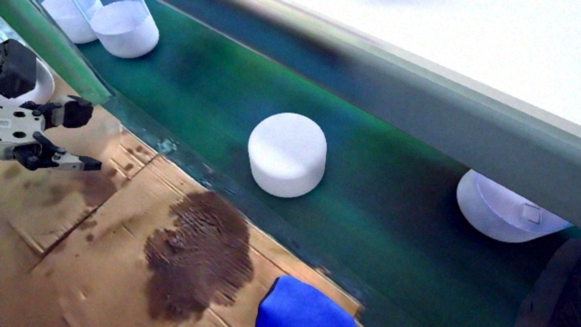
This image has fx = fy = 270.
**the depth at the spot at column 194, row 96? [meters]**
0.684 m, roughly.

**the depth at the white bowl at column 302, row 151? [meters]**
0.498 m, roughly.

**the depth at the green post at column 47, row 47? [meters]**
0.522 m, roughly.

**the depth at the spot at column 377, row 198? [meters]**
0.543 m, roughly.

